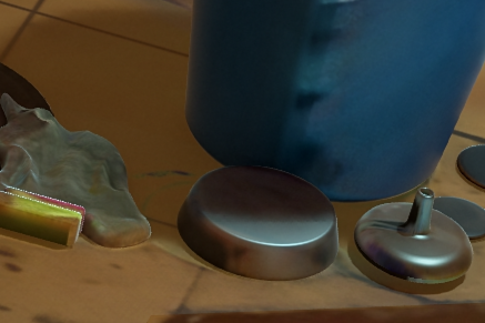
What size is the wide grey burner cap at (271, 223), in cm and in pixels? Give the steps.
True size ≈ 12.6 cm
Endpoints: (176, 223), (337, 223)
Size in the image = 337 - 176 = 161 px
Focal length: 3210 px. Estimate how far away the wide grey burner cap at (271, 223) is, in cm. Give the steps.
Depth = focal length × true size / size in the image = 3210 × 12.6 / 161 = 251.2 cm
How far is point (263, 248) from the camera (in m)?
2.483
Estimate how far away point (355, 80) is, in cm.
252.8
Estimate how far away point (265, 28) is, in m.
2.527
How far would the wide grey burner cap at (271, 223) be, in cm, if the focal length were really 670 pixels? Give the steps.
Depth = focal length × true size / size in the image = 670 × 12.6 / 161 = 52.4 cm
